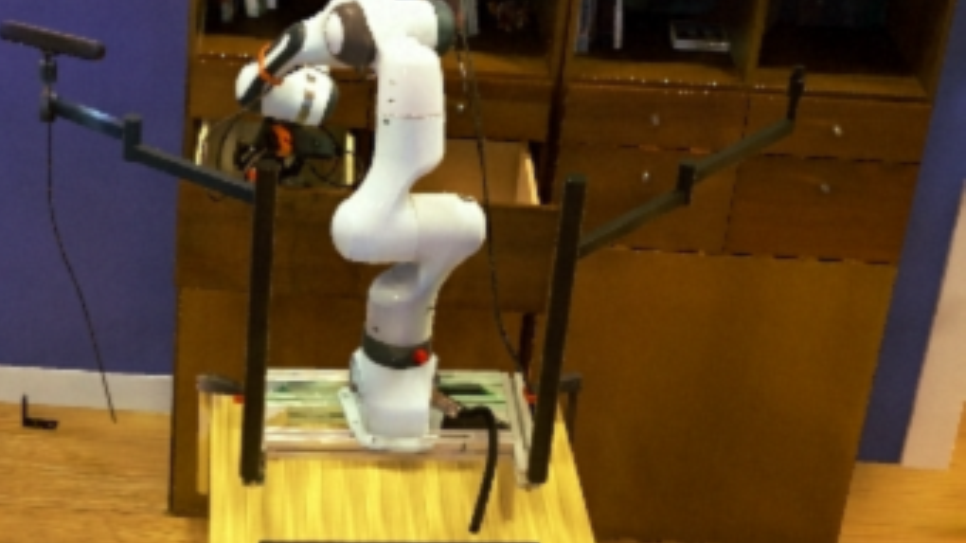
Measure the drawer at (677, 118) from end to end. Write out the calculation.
Real size ≈ 34.8 cm
Endpoints: (562, 112), (743, 122)
Size in the image = √((743 − 562)² + (122 − 112)²) = 181 px
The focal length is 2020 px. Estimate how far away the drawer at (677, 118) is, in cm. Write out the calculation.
Distance = focal length × real size ÷ size in the image = 2020 × 34.8 ÷ 181 = 388.4 cm
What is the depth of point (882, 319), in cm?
407.0
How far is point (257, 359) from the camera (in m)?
3.129
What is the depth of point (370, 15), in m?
3.263
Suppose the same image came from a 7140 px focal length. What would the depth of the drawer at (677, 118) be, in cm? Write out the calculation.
Distance = focal length × real size ÷ size in the image = 7140 × 34.8 ÷ 181 = 1372.8 cm
